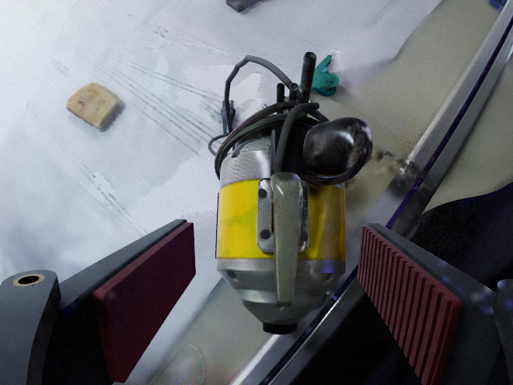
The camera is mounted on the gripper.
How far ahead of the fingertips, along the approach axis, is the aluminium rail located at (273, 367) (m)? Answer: Around 0.317 metres
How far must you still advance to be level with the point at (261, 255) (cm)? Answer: Around 9.7 centimetres
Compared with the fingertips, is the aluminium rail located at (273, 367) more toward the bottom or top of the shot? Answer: Bottom
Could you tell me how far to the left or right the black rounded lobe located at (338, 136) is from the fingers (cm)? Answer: Right 3.8 centimetres
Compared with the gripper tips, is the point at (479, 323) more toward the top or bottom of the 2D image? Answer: Bottom
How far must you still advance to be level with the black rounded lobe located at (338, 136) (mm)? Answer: Around 79 millimetres
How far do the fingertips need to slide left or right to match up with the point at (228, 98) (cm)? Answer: Left 5.6 centimetres
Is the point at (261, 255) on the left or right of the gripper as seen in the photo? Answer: Left
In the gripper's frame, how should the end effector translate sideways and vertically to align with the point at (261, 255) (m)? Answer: Left 0.011 metres, down 0.033 metres
